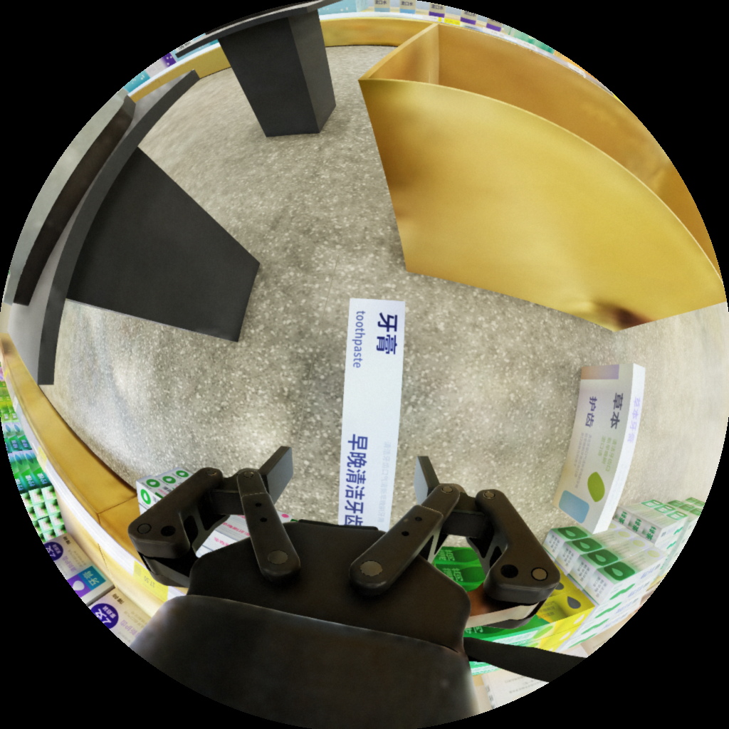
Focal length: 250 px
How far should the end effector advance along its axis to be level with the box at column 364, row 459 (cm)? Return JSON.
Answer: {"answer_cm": 5.6}
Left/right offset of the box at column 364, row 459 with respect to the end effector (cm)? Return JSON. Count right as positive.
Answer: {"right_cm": 0.3}
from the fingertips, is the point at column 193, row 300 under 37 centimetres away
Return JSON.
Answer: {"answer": true}
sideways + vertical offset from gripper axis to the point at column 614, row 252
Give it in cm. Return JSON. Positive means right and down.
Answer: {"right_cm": 26.0, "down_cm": -17.5}
